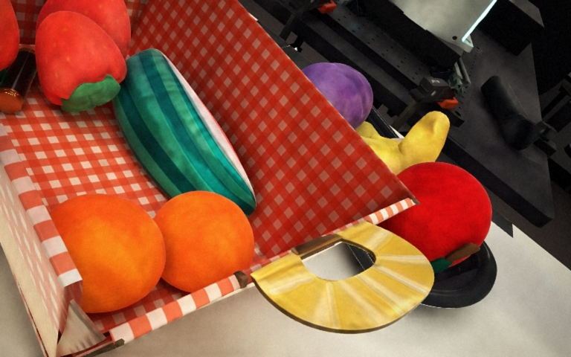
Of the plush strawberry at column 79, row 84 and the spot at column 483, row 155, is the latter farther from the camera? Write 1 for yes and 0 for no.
1
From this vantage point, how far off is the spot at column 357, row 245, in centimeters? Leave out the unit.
18.6
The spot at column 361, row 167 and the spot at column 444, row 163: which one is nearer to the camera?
spot at column 361, row 167
